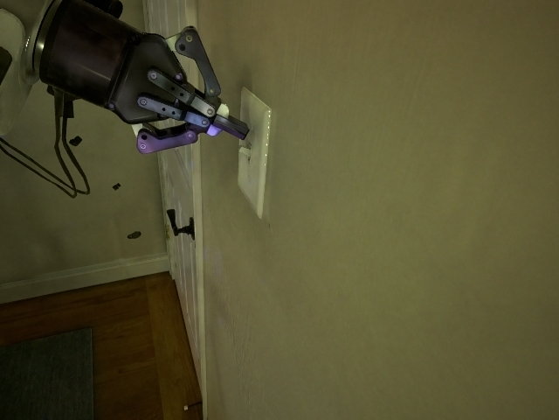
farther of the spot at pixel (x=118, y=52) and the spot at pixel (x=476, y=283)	the spot at pixel (x=118, y=52)
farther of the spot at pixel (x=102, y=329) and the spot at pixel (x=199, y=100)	the spot at pixel (x=102, y=329)
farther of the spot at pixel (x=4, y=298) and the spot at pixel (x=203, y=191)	the spot at pixel (x=4, y=298)
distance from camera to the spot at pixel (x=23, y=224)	62 in
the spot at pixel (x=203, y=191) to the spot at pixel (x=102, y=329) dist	54 in
